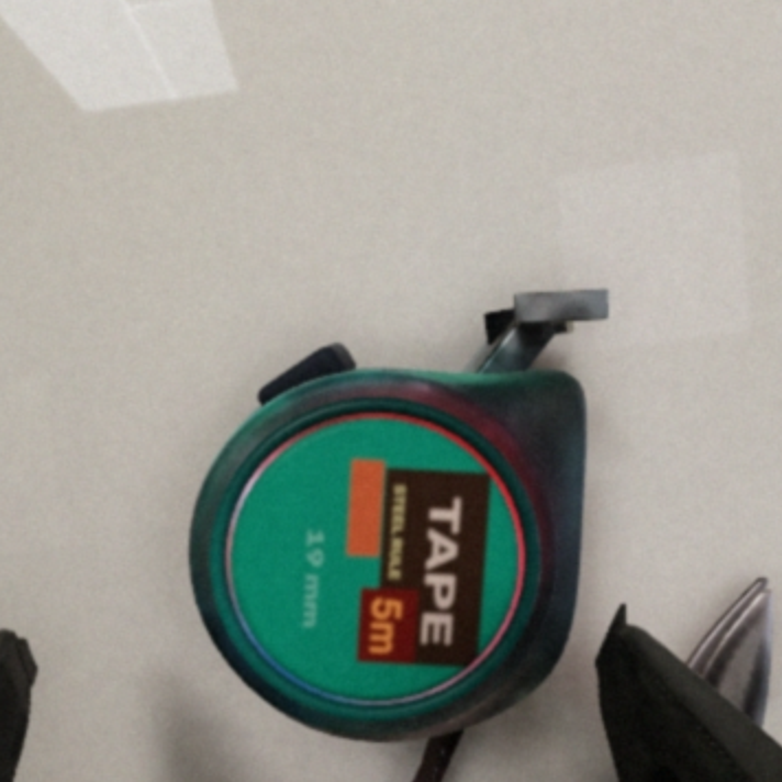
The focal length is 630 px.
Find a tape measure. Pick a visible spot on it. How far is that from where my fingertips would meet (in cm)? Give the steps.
Where the fingertips would meet: at (316, 652), depth ≈ 10.2 cm
Tape measure: at (348, 517), depth ≈ 9.7 cm
Forward = object depth - fingertip depth = 9.7 - 10.2 = -0.5 cm
Right of the fingertips ≈ 0.5 cm
Down from the fingertips ≈ -2.3 cm
Distance = √(forward² + right² + down²) = √((-0.5)² + 0.5² + (-2.3)²) = 2.4 cm
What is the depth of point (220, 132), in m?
0.135
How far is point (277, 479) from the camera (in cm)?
9.7
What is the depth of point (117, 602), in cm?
14.4
